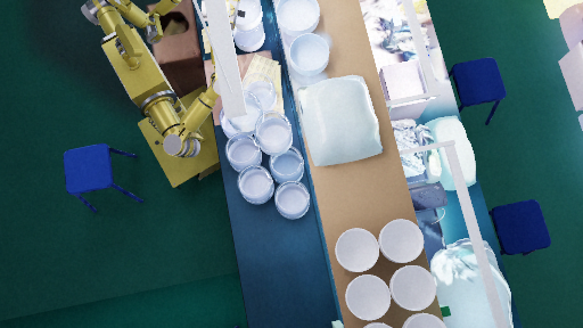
If you measured straight from the stool at column 514, row 234 to the white cup at column 310, row 60 with a ruler, what would you get?
(a) 271 cm
(b) 154 cm
(c) 87 cm
(d) 50 cm
Answer: (b)
In the real world, how wide is the white cup at column 310, row 60?
(a) 37 cm
(b) 9 cm
(c) 5 cm
(d) 18 cm
Answer: (d)
